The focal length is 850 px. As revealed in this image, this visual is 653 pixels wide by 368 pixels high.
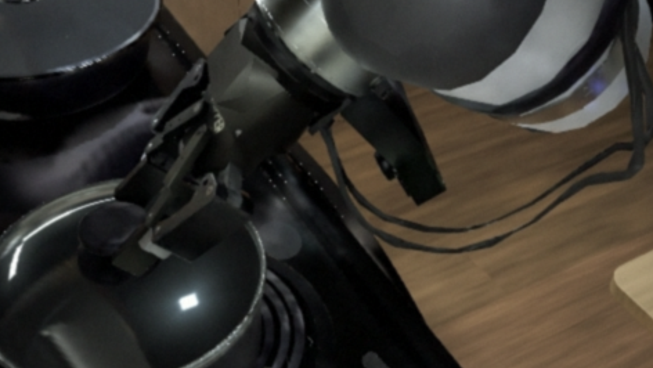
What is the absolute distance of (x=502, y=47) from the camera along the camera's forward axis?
0.991ft

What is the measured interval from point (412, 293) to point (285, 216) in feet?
3.975

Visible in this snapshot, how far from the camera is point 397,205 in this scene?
2156mm

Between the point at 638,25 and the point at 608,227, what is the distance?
1838mm

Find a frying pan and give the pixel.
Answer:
(54, 97)

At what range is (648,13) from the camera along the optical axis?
384mm

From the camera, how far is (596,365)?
1.783 m

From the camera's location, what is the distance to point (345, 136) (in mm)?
2372

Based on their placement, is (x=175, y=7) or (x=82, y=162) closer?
(x=82, y=162)

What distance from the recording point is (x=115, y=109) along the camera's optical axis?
87.5 cm

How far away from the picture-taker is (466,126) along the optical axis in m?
2.422

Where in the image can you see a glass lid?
(69, 0)

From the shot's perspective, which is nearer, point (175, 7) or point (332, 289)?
point (332, 289)

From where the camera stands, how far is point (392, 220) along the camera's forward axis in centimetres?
53.7

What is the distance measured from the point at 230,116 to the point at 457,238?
1.658 meters

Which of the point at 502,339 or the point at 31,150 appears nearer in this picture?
the point at 31,150

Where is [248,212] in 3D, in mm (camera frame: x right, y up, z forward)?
(-42, -15, 458)

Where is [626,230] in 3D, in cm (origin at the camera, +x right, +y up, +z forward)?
(75.3, -11.6, 210.7)

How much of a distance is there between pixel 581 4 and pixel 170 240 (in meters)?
0.257
